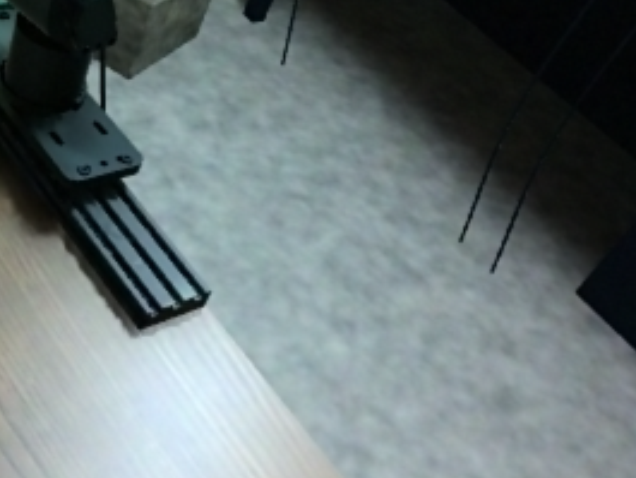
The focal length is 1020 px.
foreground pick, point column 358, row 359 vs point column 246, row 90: point column 358, row 359
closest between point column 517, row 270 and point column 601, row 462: point column 601, row 462
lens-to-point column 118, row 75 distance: 7 feet
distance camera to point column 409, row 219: 7 feet
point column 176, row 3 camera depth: 7 feet
